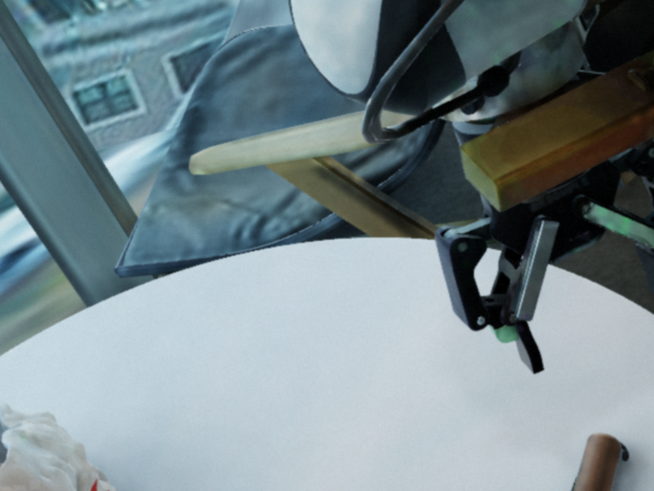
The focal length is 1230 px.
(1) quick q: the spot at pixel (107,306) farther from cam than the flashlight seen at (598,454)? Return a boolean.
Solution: true
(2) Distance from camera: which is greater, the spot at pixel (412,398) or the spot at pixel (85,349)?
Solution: the spot at pixel (85,349)
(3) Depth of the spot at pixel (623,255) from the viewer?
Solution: 2.15 m
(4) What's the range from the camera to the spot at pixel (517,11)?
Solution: 0.53 m
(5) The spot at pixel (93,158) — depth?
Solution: 2.23 m
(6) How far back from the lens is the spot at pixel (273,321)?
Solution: 1.18 m
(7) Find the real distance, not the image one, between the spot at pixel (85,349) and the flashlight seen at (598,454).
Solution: 0.58 m
